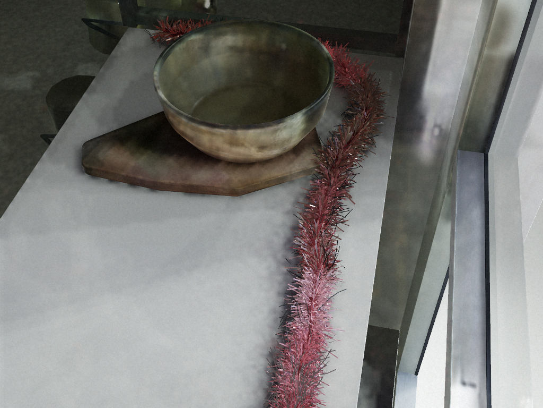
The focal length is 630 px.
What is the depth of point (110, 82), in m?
1.37
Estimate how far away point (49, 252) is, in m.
1.06
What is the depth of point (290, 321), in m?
0.96
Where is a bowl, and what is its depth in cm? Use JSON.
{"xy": [243, 100], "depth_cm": 127.0}
